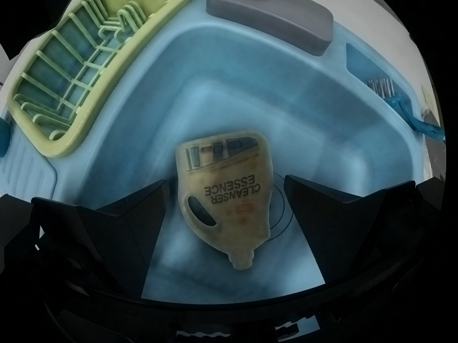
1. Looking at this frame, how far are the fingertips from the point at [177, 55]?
9.1 cm
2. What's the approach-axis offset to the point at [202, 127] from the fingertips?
3.5 cm
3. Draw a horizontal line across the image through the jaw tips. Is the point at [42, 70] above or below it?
above
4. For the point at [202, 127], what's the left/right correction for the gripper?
left by 1.7 cm
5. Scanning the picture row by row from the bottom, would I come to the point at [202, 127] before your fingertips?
no
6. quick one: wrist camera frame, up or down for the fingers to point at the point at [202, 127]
up
